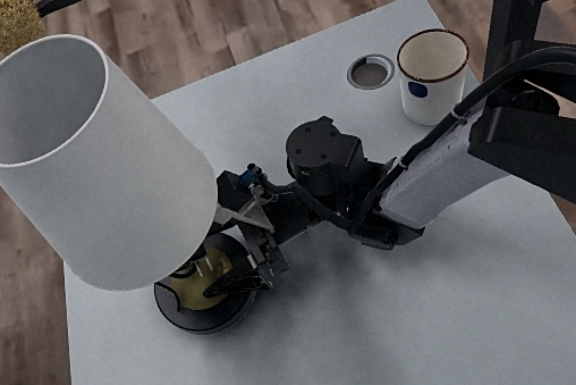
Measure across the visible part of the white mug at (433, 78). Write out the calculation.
True span ≈ 11.6 cm
Endpoints: (433, 28), (433, 124)
Span in pixels = 124 − 28 = 96 px
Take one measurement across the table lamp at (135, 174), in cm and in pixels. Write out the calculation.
True span ≈ 14.2 cm
Endpoints: (56, 251), (180, 131)
Span in pixels = √((180 − 56)² + (251 − 131)²) = 173 px
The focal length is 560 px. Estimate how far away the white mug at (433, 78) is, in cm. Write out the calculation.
Distance from the camera = focal length × true span ÷ span in pixels = 560 × 11.6 ÷ 96 = 67.7 cm
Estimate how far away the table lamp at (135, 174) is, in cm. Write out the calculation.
Distance from the camera = focal length × true span ÷ span in pixels = 560 × 14.2 ÷ 173 = 46.0 cm
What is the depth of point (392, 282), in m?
0.638
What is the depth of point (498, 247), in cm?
61.9
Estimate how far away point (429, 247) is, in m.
0.643
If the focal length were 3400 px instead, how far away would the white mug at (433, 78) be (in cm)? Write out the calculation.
Distance from the camera = focal length × true span ÷ span in pixels = 3400 × 11.6 ÷ 96 = 410.8 cm
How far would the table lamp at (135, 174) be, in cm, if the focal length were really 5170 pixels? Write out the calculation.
Distance from the camera = focal length × true span ÷ span in pixels = 5170 × 14.2 ÷ 173 = 424.4 cm
